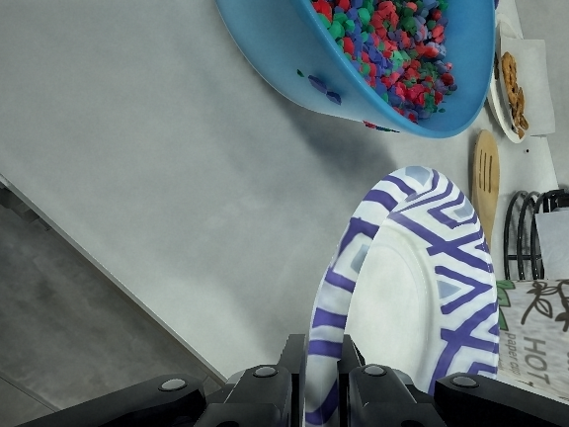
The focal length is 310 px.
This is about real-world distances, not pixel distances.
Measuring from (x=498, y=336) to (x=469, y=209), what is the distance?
8.0 cm

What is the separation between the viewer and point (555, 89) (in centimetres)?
44.5

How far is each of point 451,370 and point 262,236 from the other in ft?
0.433

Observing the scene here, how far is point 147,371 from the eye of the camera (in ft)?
3.043

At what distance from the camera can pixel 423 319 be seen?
0.594 ft

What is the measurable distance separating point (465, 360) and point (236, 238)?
0.477ft

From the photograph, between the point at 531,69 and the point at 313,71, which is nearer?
the point at 313,71

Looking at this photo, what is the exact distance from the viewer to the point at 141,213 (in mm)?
121

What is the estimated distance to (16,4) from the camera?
0.344 feet

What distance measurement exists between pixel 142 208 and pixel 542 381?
0.806ft

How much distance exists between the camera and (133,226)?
4.71 inches

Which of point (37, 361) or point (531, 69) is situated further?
point (37, 361)

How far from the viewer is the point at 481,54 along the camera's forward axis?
0.557ft

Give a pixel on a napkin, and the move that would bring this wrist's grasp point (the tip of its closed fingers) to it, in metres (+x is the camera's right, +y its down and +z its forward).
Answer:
(534, 117), offset (0.302, -0.177, 0.246)

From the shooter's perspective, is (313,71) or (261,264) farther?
(261,264)

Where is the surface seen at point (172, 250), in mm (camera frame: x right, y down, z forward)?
(-42, 14, 127)

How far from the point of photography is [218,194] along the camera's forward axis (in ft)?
0.456

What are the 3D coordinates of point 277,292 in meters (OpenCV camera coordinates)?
(-0.003, 0.038, 0.154)
